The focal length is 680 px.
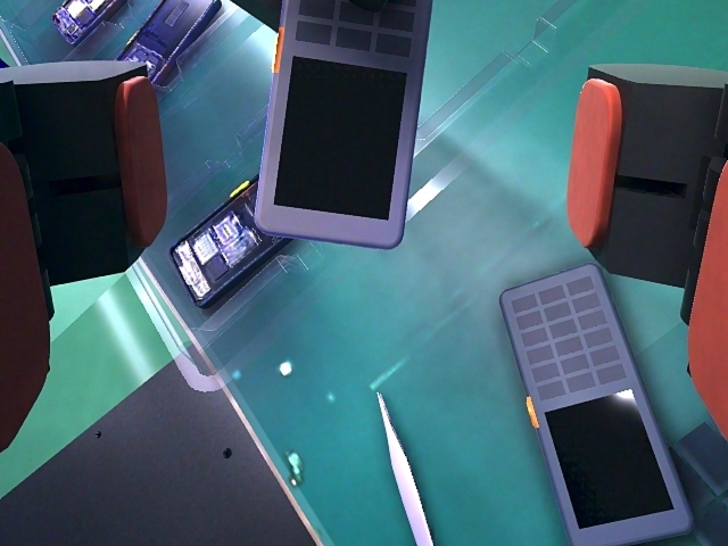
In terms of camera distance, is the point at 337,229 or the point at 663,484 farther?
the point at 663,484

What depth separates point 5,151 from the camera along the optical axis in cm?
8.2

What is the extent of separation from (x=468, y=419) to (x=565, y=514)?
0.211 ft

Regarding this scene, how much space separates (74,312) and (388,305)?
140.7 cm

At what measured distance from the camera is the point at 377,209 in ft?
0.771

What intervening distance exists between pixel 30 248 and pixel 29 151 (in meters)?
0.040

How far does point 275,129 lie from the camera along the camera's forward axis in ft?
0.764

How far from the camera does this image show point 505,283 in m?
0.355

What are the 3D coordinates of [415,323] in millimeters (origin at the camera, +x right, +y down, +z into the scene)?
(28, 27, 367)

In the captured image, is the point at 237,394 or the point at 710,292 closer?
the point at 710,292

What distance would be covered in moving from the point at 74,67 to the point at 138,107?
0.022 meters

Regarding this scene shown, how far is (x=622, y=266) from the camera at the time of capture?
0.137 meters

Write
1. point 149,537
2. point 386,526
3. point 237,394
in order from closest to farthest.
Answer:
point 386,526, point 237,394, point 149,537

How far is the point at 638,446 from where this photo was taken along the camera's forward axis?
0.296 m

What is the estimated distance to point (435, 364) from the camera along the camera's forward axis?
355mm

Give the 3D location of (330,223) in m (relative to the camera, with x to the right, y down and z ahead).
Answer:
(-0.012, -0.017, 0.234)

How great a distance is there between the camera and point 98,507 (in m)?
0.897
